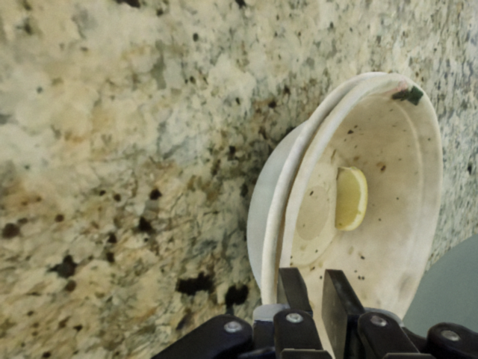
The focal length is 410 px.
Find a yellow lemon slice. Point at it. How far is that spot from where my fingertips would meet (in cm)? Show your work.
Where the fingertips would meet: pixel (308, 291), depth ≈ 16.7 cm
Yellow lemon slice: pixel (348, 215), depth ≈ 33.5 cm
Forward = object depth - fingertip depth = 33.5 - 16.7 = 16.8 cm
Right of the fingertips ≈ 6.1 cm
Down from the fingertips ≈ -1.6 cm
Straight-line distance = √(forward² + right² + down²) = √(16.8² + 6.1² + (-1.6)²) = 17.9 cm
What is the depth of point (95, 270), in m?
0.213
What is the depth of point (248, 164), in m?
0.277
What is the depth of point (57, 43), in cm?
18.3
